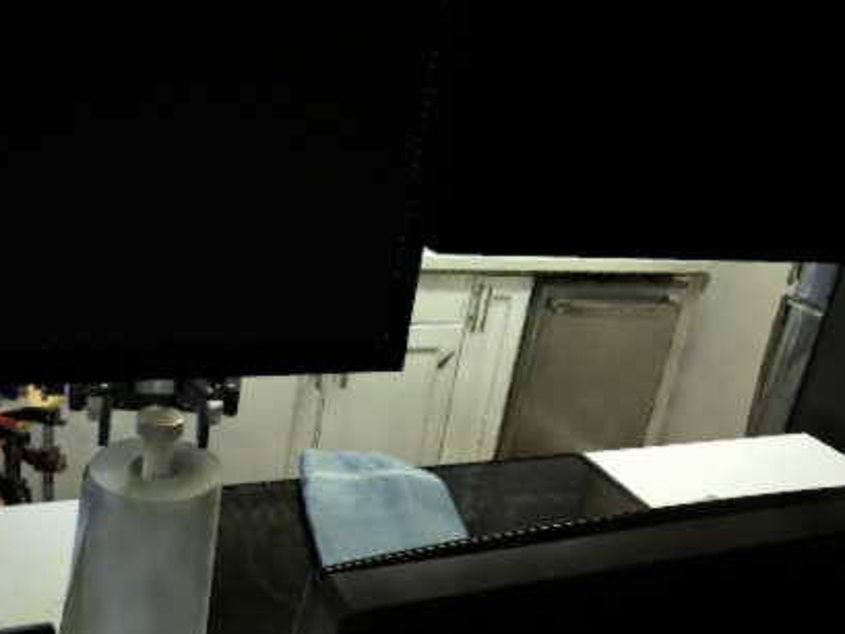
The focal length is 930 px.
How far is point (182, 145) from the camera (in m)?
0.421
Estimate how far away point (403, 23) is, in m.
0.444
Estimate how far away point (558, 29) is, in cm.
48.6
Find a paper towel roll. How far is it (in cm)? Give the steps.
Position in the image: (158, 430)
Edges: (161, 405), (161, 479)
Apparent size = 479 − 405 = 74 px
Real size ≈ 5.7 cm
Distance = focal length × real size ÷ apparent size = 930 × 5.7 ÷ 74 = 71.6 cm
